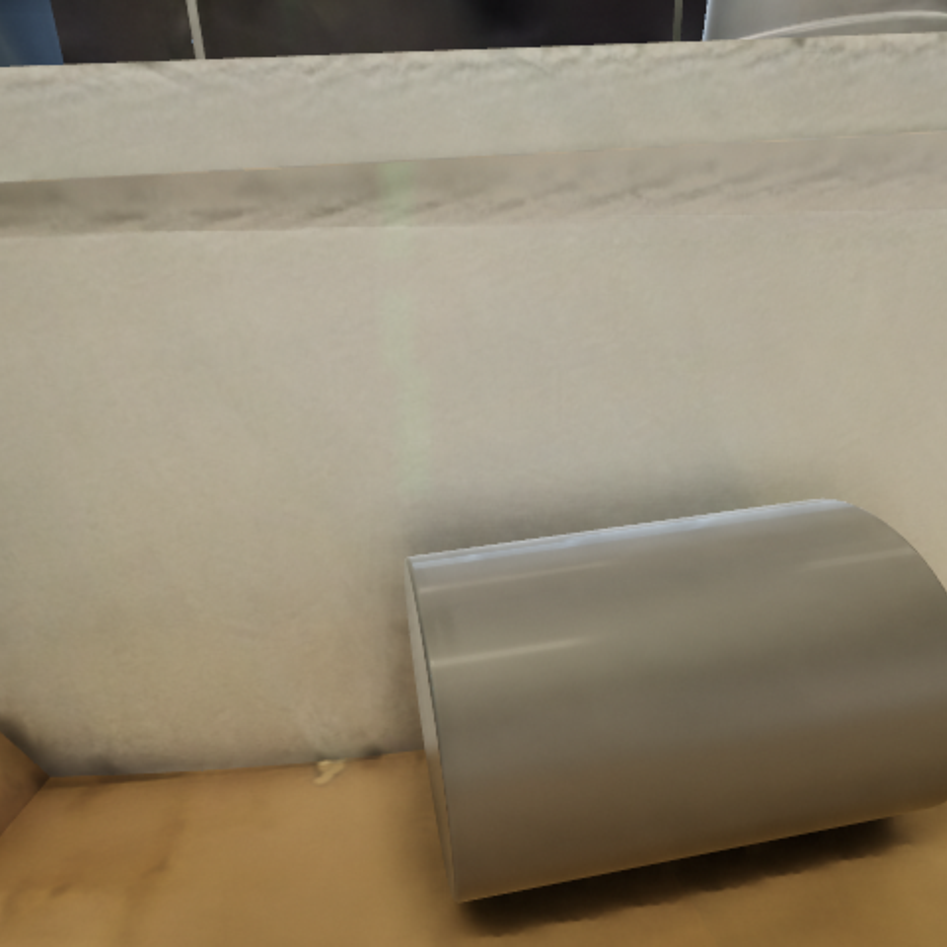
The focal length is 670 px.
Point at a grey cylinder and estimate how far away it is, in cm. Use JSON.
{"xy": [756, 673], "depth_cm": 7.2}
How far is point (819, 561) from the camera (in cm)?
7.9
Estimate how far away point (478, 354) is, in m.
0.10
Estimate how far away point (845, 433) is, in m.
0.11
